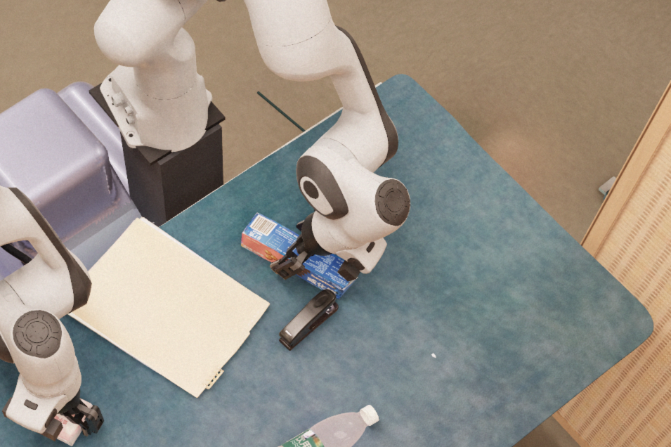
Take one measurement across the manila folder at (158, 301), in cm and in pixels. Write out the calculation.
Physical size ~ 29.7 cm
Endpoints: (98, 260), (233, 353)
Size in the image = sqrt((233 - 98)**2 + (353 - 260)**2) = 164 px
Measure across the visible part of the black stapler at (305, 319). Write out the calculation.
Physical size ~ 12.4 cm
Endpoints: (280, 342), (335, 295)
Size in the image = sqrt((335 - 280)**2 + (342 - 295)**2) = 72 px
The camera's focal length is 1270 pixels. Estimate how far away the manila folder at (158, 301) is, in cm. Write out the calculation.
Depth = focal length * physical size / size in the image = 1270 * 29.7 / 164 = 230.0 cm
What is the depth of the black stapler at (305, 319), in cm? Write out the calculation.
Depth = focal length * physical size / size in the image = 1270 * 12.4 / 72 = 218.7 cm
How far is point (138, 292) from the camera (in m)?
2.201
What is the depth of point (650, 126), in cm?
191.9
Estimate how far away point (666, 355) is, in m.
2.291
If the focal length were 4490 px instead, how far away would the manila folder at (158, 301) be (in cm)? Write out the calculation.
Depth = focal length * physical size / size in the image = 4490 * 29.7 / 164 = 813.1 cm
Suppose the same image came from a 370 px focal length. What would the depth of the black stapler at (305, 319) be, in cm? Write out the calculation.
Depth = focal length * physical size / size in the image = 370 * 12.4 / 72 = 63.7 cm
